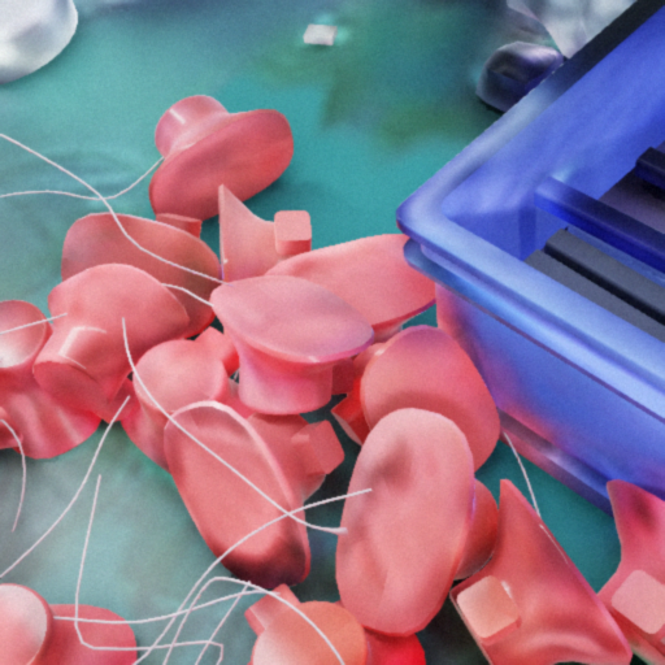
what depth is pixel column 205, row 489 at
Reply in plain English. About 40.1 centimeters.
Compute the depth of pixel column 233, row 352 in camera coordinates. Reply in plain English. I'd estimate 43.6 centimeters.
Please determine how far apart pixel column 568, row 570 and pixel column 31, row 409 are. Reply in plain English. I'd say 24.8 centimeters.
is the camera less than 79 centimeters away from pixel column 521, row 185 Yes
